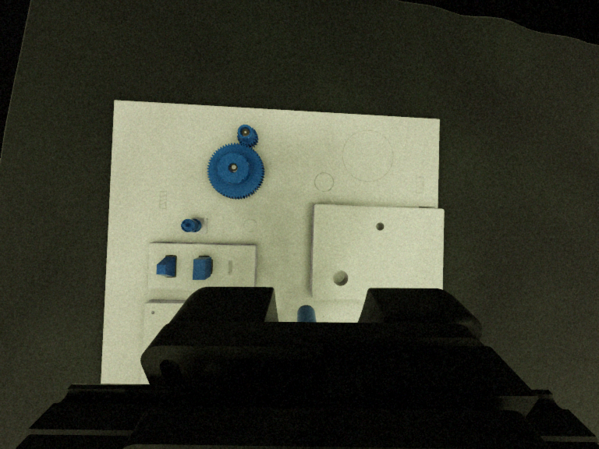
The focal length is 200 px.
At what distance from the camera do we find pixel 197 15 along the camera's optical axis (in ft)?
0.78

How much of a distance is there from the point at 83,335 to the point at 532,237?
557mm

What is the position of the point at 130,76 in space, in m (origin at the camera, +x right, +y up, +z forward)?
(-0.199, 0.174, 0.233)

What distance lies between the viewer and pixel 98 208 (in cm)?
23.0

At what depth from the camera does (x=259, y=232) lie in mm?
231

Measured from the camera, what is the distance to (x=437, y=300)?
0.144ft

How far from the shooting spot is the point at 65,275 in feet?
0.74

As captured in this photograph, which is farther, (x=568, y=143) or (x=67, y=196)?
(x=568, y=143)

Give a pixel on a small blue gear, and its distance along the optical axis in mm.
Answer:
[249, 140], 218 mm

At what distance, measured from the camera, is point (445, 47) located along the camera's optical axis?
25.1cm

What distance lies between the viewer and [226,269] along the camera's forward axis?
22.0cm

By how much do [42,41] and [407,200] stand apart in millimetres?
460

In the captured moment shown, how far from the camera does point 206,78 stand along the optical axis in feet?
0.78

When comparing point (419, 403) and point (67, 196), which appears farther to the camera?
point (67, 196)

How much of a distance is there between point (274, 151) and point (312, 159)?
0.04m

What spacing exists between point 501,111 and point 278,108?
286 millimetres

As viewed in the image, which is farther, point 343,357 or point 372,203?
point 372,203

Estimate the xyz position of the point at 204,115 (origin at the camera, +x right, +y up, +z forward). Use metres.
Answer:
(-0.110, 0.126, 0.230)
